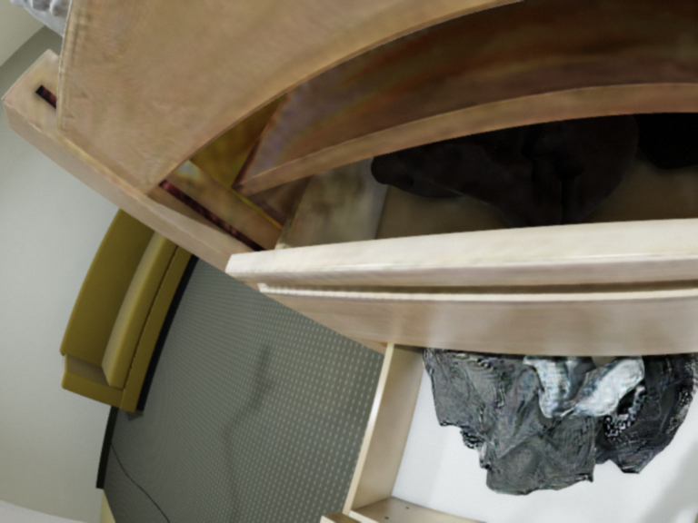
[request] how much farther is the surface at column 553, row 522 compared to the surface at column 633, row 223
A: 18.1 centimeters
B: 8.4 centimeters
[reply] A
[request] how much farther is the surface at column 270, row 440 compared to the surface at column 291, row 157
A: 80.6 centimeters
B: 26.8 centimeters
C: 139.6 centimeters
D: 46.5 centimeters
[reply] A
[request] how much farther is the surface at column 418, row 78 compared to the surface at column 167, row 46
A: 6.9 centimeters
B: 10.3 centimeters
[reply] B
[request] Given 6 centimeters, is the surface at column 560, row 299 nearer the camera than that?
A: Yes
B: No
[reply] B
